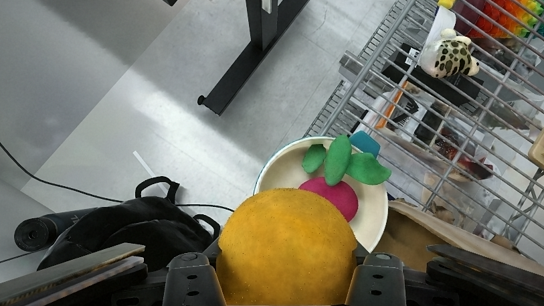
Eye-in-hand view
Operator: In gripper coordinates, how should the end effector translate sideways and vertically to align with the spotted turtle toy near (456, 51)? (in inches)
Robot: Move 7.2 in right and 6.6 in up.
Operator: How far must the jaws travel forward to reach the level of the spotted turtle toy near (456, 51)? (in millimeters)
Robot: Approximately 163 mm.
